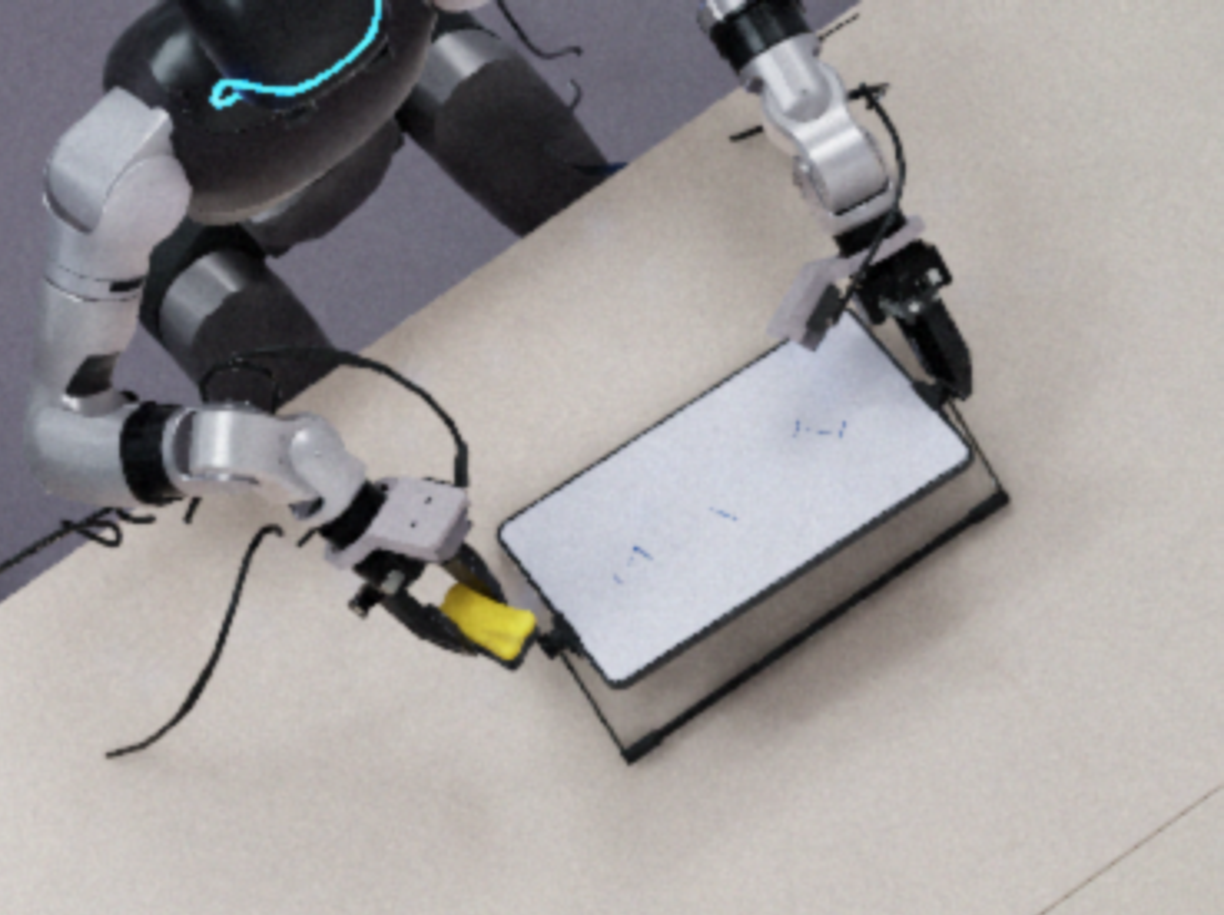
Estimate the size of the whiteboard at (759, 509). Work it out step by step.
Real size ~ 32.2 cm
Endpoints: (547, 657), (944, 381)
Size in the image = sqrt((944 - 547)**2 + (657 - 381)**2) = 484 px
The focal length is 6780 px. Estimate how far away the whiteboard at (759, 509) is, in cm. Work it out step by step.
Distance = focal length * real size / size in the image = 6780 * 32.2 / 484 = 451.1 cm
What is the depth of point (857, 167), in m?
4.469
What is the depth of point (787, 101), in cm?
447.8
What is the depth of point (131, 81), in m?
4.402
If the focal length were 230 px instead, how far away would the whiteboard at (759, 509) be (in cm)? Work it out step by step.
Distance = focal length * real size / size in the image = 230 * 32.2 / 484 = 15.3 cm
